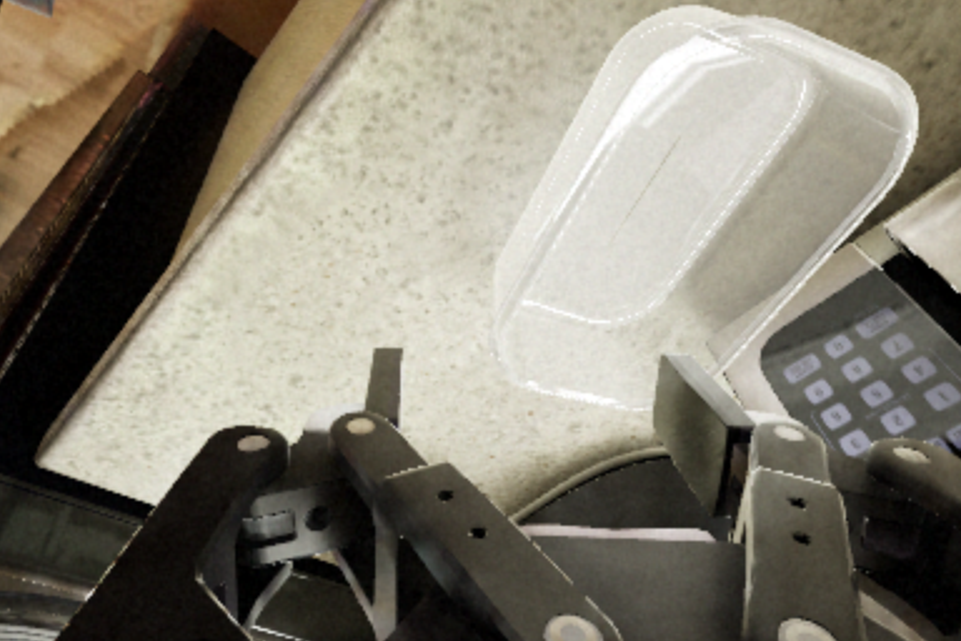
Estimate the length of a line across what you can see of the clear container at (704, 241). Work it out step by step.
True size ≈ 13.3 cm
Edge pixels: (558, 147), (805, 282)
Apparent size = sqrt((805 - 558)^2 + (282 - 147)^2) = 281 px
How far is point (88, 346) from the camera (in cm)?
53.1
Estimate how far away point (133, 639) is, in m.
0.072
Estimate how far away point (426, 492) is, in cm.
9.2
